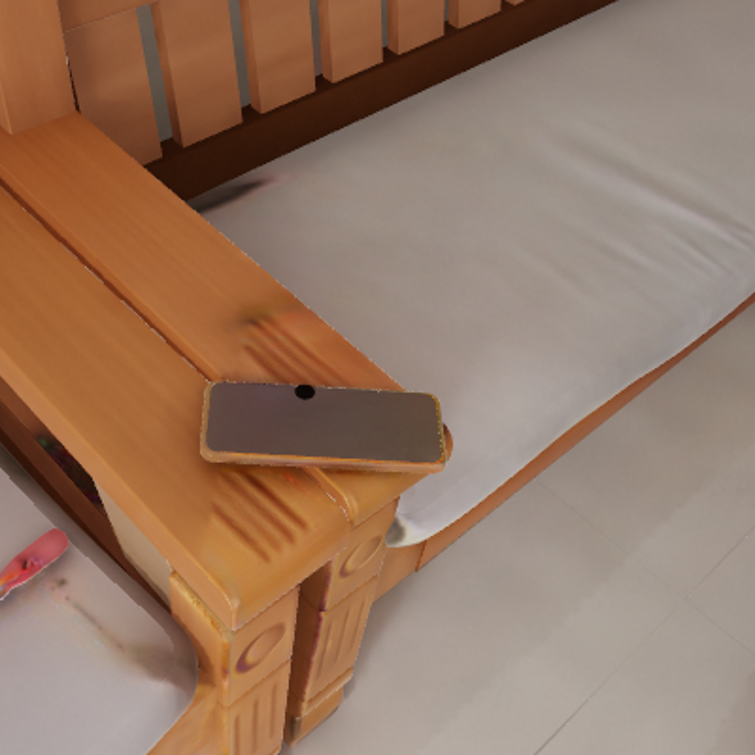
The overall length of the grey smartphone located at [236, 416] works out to 7 inches.
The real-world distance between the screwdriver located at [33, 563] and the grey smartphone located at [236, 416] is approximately 9 inches.
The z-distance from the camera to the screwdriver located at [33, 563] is 33 inches.
